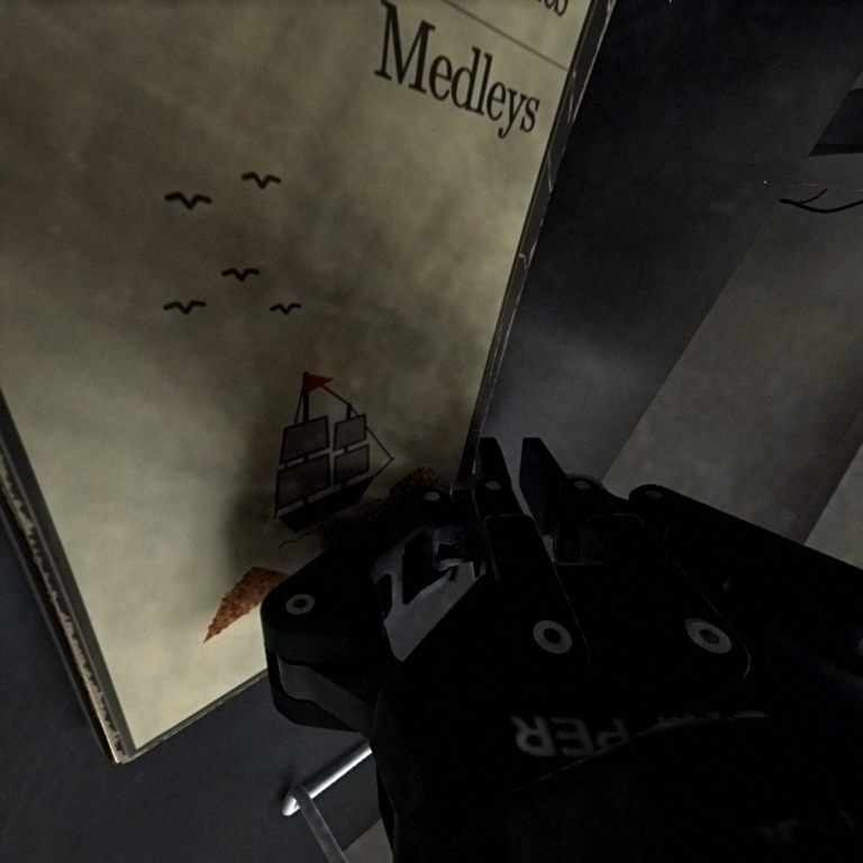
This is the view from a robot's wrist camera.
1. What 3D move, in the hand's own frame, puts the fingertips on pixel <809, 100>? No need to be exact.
9 inches to the right / 7 inches up / 7 inches forward.
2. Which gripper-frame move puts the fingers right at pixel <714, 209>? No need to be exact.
5 inches to the right / 4 inches up / 5 inches forward.
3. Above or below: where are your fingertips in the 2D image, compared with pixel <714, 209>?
Below.
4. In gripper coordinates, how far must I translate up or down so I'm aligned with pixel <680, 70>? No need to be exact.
5 inches up.
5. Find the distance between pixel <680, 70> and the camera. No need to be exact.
6 inches.
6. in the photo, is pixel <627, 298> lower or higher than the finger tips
Higher.
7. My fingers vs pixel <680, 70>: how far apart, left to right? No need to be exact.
2 inches to the right.
